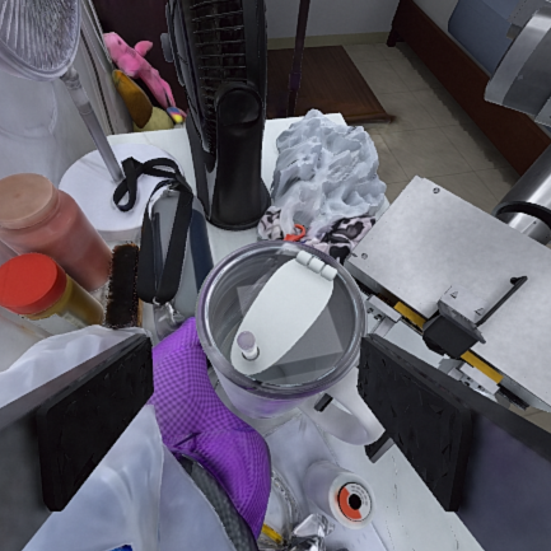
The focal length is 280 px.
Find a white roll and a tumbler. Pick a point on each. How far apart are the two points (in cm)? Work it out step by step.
White roll: pixel (355, 504), depth ≈ 25.5 cm
Tumbler: pixel (309, 306), depth ≈ 16.7 cm
Difference in the image plane ≈ 19.0 cm
Depth difference = 25.5 − 16.7 = 8.8 cm
Straight-line distance = √(difference in the image plane² + depth difference²) = √(19.0² + 8.8²) = 20.9 cm
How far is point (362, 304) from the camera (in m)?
0.168
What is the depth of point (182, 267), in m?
0.360
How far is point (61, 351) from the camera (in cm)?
28.3
